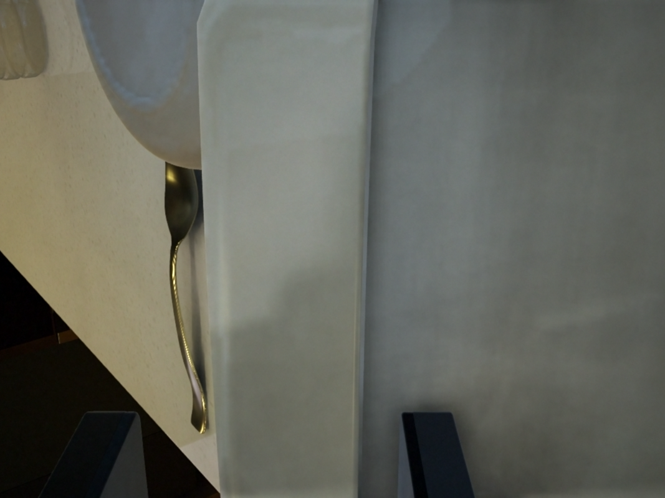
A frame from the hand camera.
Is the distance from the camera to pixel (x=273, y=198) smaller than the distance from the camera to the steel spoon @ (x=177, y=180)? (yes/no) yes
What distance is pixel (x=134, y=493) from the camera at? (Unit: centimetres) The z-distance from the camera to pixel (x=134, y=493) is 10.4 centimeters.
How much distance separates the camera from pixel (x=647, y=10)? (Unit: centimetres) The range from the camera to pixel (x=647, y=10) is 8.5 centimeters.
Estimate how far from the lens pixel (x=224, y=169) is. (Unit: centimetres) The camera depth at pixel (x=224, y=169) is 9.4 centimeters.
How far into the scene is pixel (x=621, y=134), counting from the camera? (Unit: centimetres) The photo places pixel (x=621, y=134) at a depth of 9.0 centimeters.
